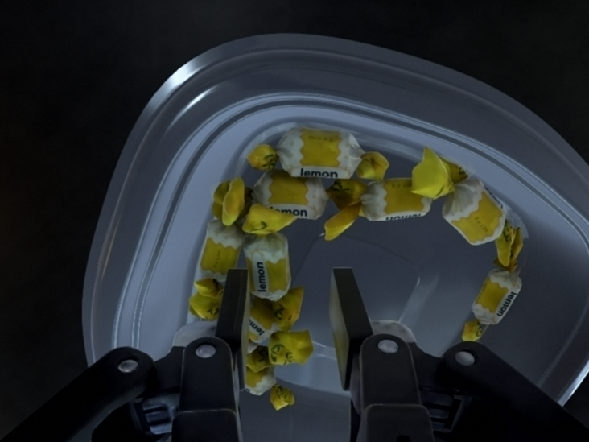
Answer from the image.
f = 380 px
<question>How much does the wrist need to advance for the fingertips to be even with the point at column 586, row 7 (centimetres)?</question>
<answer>1.1 cm</answer>
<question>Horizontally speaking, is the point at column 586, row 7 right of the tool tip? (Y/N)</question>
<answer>Y</answer>
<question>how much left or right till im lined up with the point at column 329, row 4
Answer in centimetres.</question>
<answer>right: 1.3 cm</answer>
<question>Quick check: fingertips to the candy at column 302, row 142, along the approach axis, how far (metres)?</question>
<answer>0.005 m</answer>
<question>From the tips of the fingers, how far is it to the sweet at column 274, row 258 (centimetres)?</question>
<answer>1.3 cm</answer>
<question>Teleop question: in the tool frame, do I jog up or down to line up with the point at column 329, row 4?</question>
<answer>up</answer>
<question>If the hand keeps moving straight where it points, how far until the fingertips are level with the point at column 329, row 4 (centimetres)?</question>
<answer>1.9 cm</answer>
